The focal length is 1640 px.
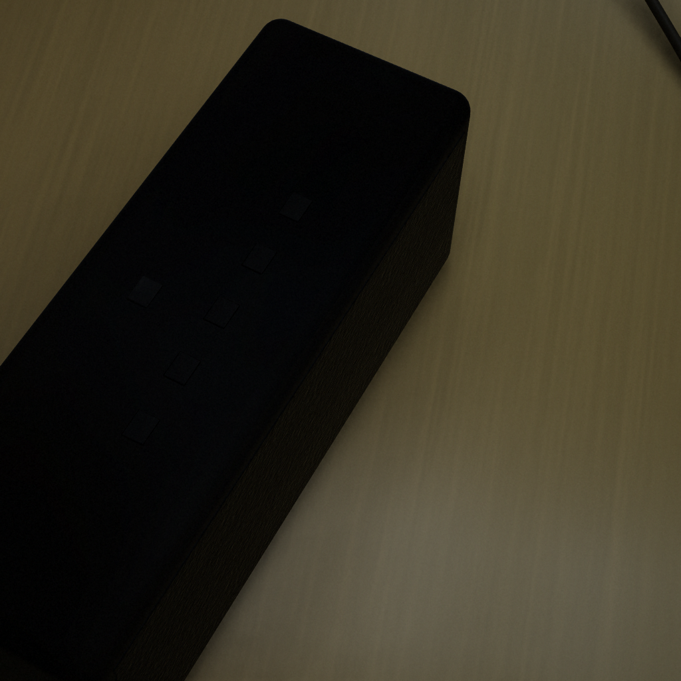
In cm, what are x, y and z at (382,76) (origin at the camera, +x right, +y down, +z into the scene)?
(1.1, -6.9, 43.1)

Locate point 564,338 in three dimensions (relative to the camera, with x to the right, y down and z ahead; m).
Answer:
(0.065, -0.001, 0.475)

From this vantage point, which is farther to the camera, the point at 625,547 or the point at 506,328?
the point at 506,328

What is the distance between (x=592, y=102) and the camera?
1.718ft

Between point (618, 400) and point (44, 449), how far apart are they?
0.174m

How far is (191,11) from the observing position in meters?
0.539

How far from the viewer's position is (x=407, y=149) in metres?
0.418

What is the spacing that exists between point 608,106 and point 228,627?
21.2cm

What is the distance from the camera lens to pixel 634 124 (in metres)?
0.519

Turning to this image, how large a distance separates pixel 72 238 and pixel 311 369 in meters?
0.127

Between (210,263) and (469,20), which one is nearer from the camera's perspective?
(210,263)

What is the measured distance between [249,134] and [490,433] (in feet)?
0.358

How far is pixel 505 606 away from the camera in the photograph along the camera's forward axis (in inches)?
16.90

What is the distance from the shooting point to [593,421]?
460mm

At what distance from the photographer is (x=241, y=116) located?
1.386ft

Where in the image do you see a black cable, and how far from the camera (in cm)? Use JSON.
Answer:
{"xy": [653, 7], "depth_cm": 53.7}

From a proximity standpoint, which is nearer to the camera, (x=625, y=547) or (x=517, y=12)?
(x=625, y=547)

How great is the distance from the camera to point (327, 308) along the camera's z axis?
15.44 inches
